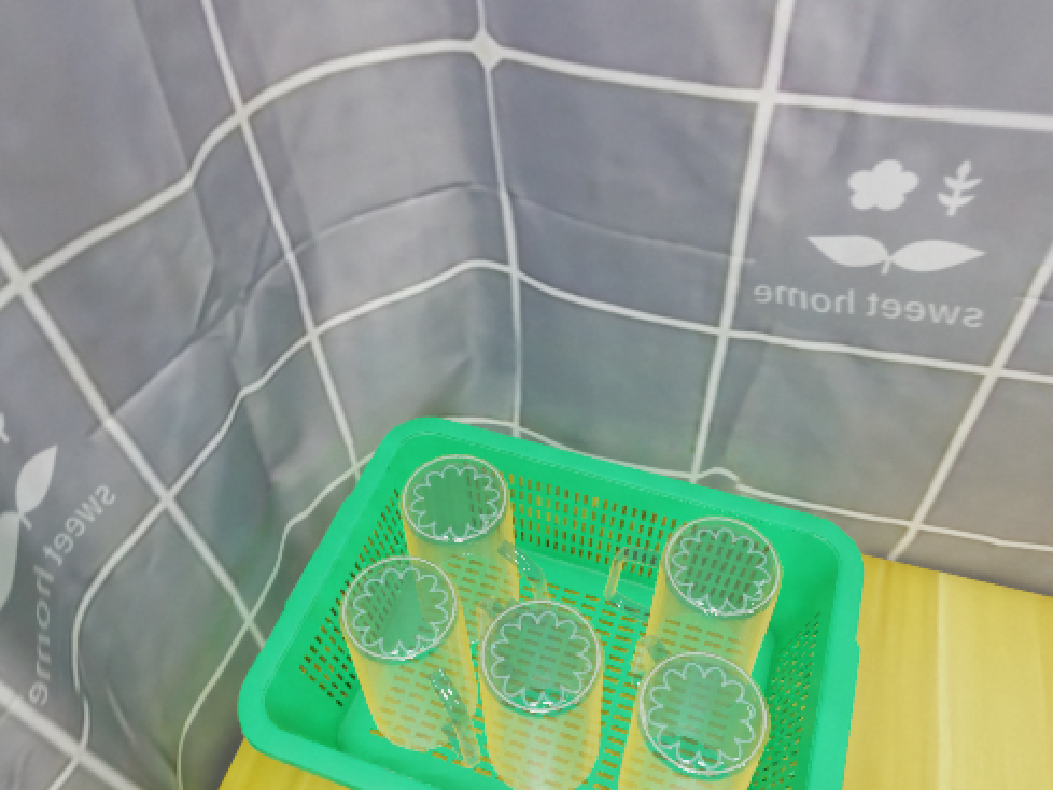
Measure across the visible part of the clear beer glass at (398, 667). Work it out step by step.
Actual size ≈ 7.2 cm
Endpoints: (357, 676), (471, 653)
Size in the image = √((471 - 357)² + (676 - 653)²) = 116 px
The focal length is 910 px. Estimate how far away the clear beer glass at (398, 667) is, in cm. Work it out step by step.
Distance = focal length · actual size / size in the image = 910 · 7.2 / 116 = 56.5 cm
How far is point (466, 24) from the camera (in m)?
0.487
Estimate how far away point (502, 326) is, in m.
0.659
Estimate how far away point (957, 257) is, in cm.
48.3
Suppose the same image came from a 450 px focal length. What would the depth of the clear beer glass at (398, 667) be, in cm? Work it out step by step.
Distance = focal length · actual size / size in the image = 450 · 7.2 / 116 = 27.9 cm
